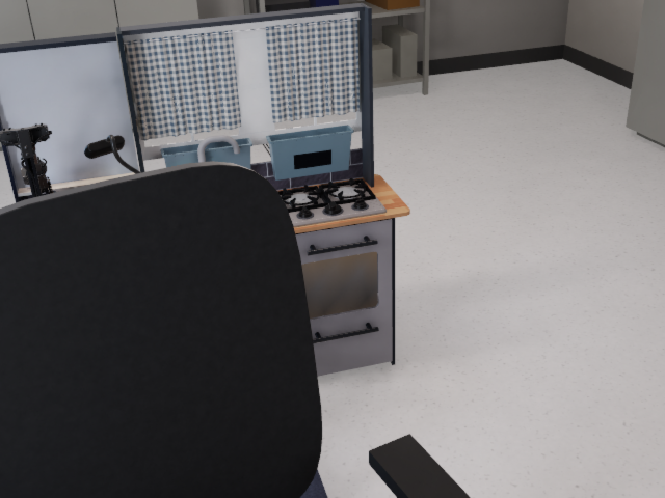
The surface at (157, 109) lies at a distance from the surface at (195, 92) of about 0.11 meters.
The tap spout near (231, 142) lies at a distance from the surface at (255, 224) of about 1.16 meters.
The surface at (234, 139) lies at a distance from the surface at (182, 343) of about 1.21 meters.
